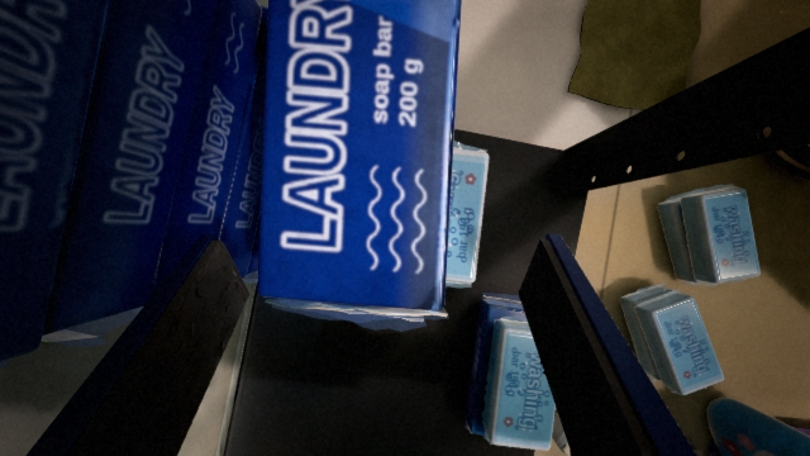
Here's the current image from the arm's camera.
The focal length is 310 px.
1. How far should the hand move laterally to line up with the light blue pack @ x=724, y=213? Give it in cm. Roughly is fine. Leave out the unit. Use signs: + is right.
35
2. Left or right: where is the blue pack @ x=323, y=86 relative to the jaws?
left
3. How far do I shift left or right to line up with the point at x=448, y=266? Give it in cm. Roughly is fine. Leave out the unit. Use signs: + is right.
4
4. Camera view: the point at x=727, y=212 left or right of the gripper?
right
5. For alignment with the point at x=514, y=393, what lateral step should the arm take? Give it in cm. Roughly is fine. Leave out the unit. Positive means right.
10
